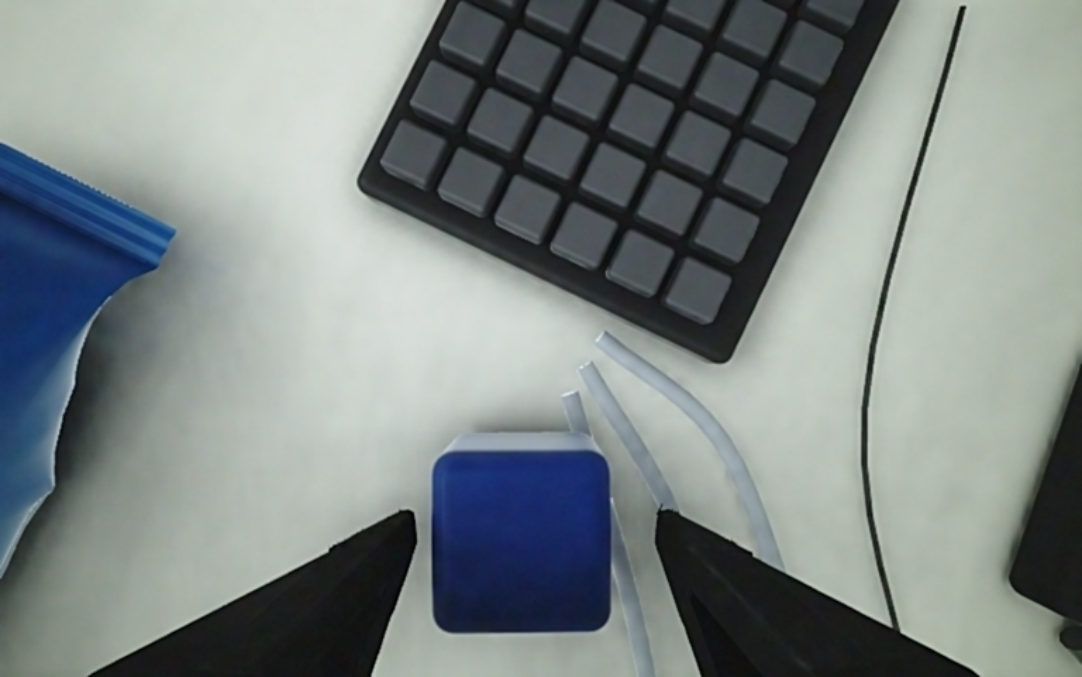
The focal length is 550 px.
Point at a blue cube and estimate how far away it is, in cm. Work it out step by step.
Position in the image: (519, 501)
Endpoints: (521, 433), (521, 633)
Size in pixels = 633 − 433 = 200 px
Real size ≈ 5.1 cm
Distance = focal length × real size ÷ size in pixels = 550 × 5.1 ÷ 200 = 14.0 cm
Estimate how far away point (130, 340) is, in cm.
17.8
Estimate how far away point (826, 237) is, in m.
0.181
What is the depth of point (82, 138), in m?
0.179
